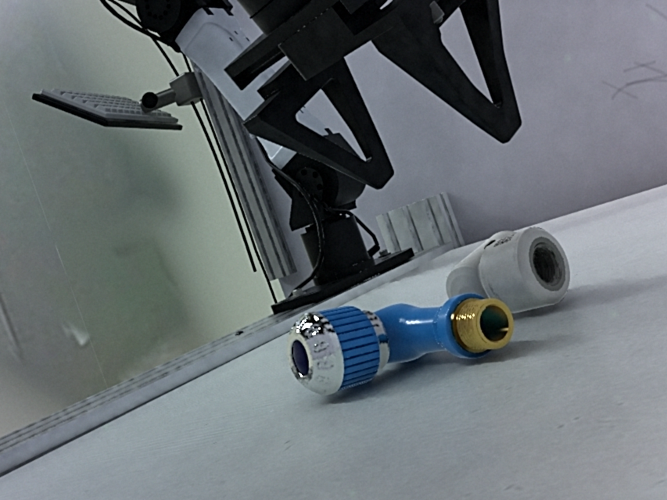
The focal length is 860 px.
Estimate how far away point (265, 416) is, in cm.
41.0
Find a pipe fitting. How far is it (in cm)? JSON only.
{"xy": [514, 256], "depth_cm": 41.4}
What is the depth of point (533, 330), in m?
0.386
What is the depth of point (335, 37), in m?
0.348
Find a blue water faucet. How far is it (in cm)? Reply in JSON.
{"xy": [328, 351], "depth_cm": 37.9}
